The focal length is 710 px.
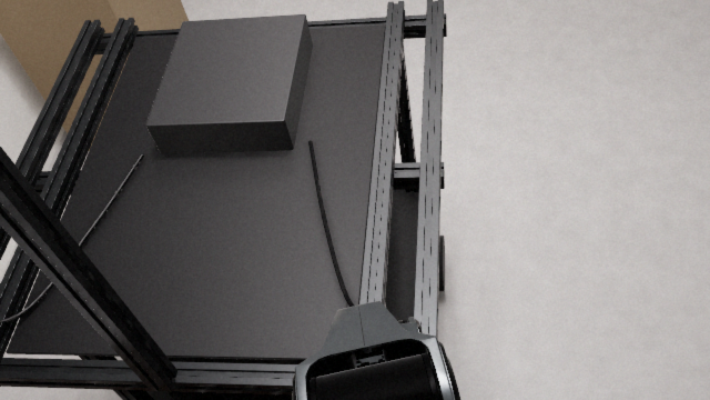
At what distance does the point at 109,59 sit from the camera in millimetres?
1333

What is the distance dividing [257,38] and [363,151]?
0.289 metres

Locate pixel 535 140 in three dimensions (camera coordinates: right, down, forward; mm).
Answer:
(526, -173, 2076)

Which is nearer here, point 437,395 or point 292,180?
point 437,395

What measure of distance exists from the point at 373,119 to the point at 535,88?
118.2cm

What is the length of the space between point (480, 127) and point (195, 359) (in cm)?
121.1

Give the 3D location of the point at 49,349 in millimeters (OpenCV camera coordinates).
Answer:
(-423, 207, 986)

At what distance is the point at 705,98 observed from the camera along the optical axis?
2.084 meters

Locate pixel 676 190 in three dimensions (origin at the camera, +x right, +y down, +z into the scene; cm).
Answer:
(85.8, -2.5, 190.2)

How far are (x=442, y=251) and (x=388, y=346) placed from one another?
127.9 cm

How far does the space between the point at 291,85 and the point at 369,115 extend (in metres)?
0.138

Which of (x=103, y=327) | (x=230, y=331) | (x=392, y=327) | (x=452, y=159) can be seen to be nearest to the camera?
(x=392, y=327)

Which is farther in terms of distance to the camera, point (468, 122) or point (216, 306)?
point (468, 122)

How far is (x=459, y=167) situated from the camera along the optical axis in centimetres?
205.4

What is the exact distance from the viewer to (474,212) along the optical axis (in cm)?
194.9

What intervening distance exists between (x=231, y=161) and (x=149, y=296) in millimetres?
260

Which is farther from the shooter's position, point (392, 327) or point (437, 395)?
point (392, 327)

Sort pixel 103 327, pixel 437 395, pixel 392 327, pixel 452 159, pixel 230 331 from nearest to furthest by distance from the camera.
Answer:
1. pixel 437 395
2. pixel 392 327
3. pixel 103 327
4. pixel 230 331
5. pixel 452 159

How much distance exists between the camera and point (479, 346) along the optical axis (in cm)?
170.9

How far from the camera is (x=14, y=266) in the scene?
1055mm

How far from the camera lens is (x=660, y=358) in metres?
1.629

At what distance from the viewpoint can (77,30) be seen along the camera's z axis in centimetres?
190.4

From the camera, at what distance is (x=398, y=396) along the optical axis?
0.407 m
